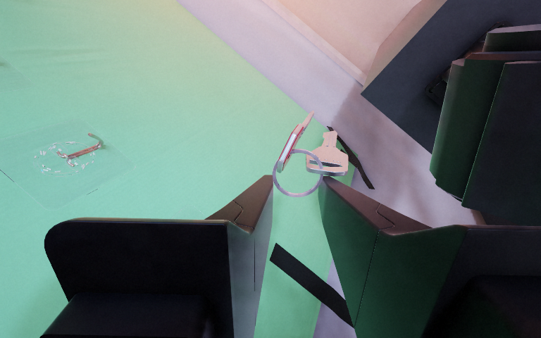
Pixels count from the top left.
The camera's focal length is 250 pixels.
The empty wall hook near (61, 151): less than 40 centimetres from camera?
Yes
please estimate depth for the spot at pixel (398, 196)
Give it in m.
It's 0.413 metres away.
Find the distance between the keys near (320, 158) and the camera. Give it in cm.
Looks like 11.1 centimetres.
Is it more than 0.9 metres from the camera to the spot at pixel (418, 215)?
No
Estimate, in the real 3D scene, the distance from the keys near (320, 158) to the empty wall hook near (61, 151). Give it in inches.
Just about 6.4 inches.
